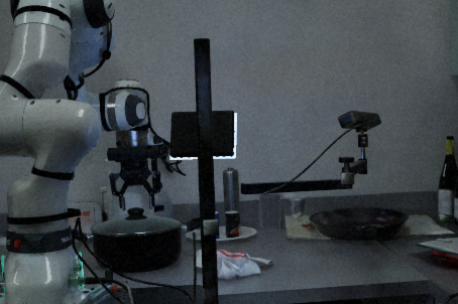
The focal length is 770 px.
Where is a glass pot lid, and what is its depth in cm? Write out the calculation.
Location: (149, 225)
Opposite edges: (106, 221), (180, 221)
Size in the image = 180 - 106 = 74 px
Real size ≈ 20.2 cm
Distance = focal length · real size / size in the image = 770 · 20.2 / 74 = 210.2 cm
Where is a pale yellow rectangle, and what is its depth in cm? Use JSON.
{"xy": [293, 223], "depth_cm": 255.3}
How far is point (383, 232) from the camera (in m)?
2.12
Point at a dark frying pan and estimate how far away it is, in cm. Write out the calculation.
Location: (350, 219)
Opposite edges: (313, 224), (403, 224)
Size in the image = 403 - 313 = 90 px
Real size ≈ 27.4 cm
Distance = focal length · real size / size in the image = 770 · 27.4 / 90 = 234.4 cm
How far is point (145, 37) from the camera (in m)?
2.46
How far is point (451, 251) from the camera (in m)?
2.04
